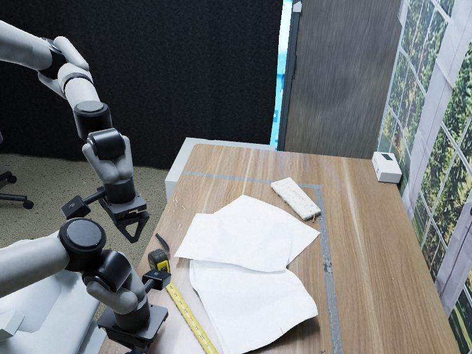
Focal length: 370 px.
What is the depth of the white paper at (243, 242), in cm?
96.7
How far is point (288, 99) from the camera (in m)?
2.44
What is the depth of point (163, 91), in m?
2.44
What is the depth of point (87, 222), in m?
0.54
